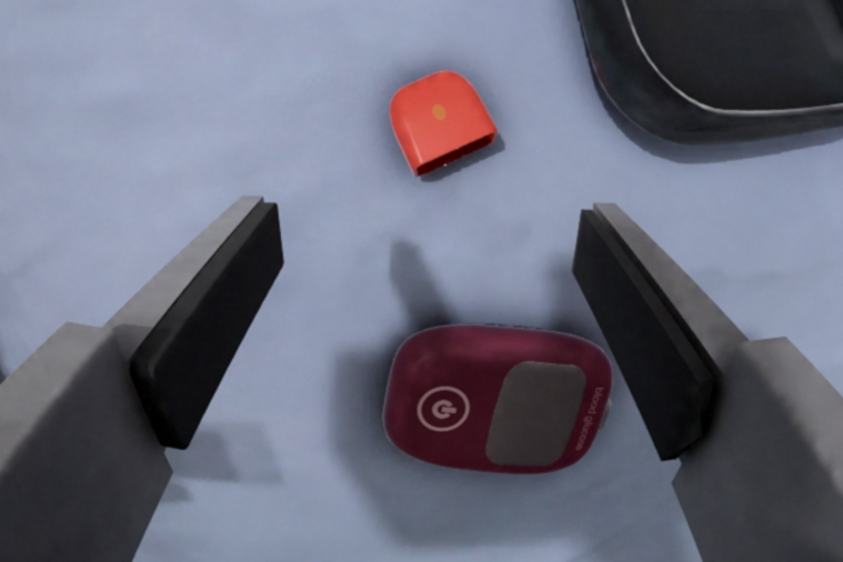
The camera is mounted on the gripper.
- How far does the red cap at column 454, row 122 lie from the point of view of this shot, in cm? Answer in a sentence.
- The distance from the camera to the red cap at column 454, row 122 is 13.8cm.
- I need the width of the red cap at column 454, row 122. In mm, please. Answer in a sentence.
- A grasp on the red cap at column 454, row 122 requires a jaw opening of about 28mm.
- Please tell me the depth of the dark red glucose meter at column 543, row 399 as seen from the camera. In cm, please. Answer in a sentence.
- The depth of the dark red glucose meter at column 543, row 399 is 14.9cm.
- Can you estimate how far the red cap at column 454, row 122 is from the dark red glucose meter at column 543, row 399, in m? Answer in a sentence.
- The dark red glucose meter at column 543, row 399 and the red cap at column 454, row 122 sit about 0.094m from each other.
